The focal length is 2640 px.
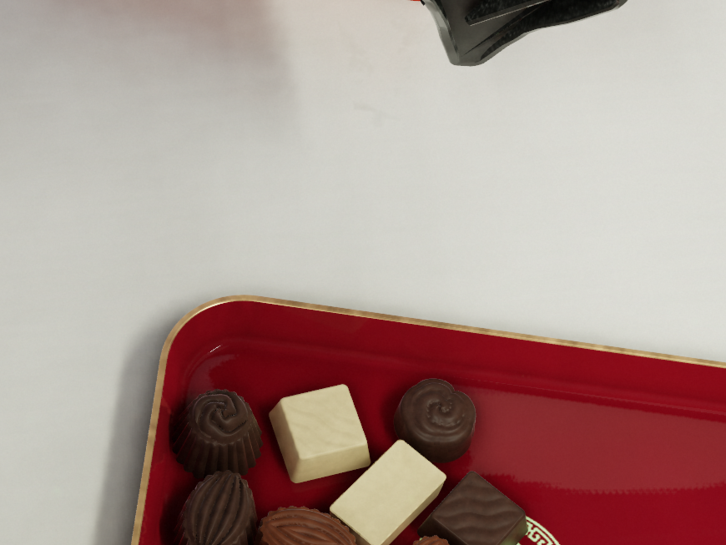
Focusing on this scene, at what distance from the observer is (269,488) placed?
88.6 cm

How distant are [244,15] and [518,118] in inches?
4.32

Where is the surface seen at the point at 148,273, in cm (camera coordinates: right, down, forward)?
(-7.5, 0.0, 92.7)

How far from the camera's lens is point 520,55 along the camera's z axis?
99.3 cm

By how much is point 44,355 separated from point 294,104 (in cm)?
13.9

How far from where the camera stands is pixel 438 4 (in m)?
0.802

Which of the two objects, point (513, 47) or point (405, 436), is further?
point (513, 47)

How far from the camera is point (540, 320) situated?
3.069 feet

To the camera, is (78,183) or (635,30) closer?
(78,183)

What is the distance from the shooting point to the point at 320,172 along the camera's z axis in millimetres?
957

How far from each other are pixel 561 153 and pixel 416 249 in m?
0.071

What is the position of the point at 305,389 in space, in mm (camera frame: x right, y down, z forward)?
(-20, 40, 907)

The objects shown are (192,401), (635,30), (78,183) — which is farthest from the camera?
(635,30)

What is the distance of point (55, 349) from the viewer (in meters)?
0.908

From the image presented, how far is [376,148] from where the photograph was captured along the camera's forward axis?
37.98 inches

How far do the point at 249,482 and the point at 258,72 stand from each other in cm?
17.0

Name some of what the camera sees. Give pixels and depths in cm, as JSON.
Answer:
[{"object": "white chocolate", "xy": [311, 436], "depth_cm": 88.2}, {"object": "dark chocolate", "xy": [433, 415], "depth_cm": 88.9}]

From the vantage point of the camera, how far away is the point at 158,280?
0.926 metres
